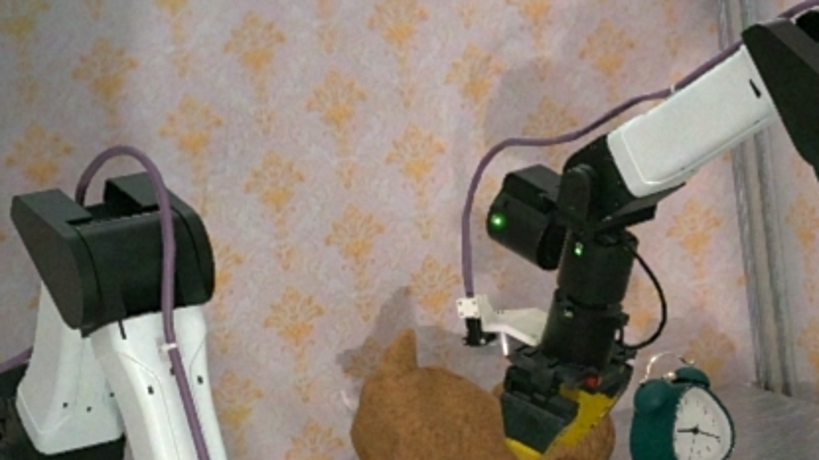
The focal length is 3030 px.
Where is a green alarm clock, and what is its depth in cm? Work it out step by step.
Position in the image: (673, 425)
Edges: (629, 437), (720, 400)
Apparent span = √((720 − 629)² + (437 − 400)²) = 98 px
Actual span ≈ 8.6 cm
Distance from the camera = focal length × actual span ÷ apparent span = 3030 × 8.6 ÷ 98 = 265.9 cm
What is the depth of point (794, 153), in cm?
293.2
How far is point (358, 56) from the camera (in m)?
2.745
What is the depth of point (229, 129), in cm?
269.0
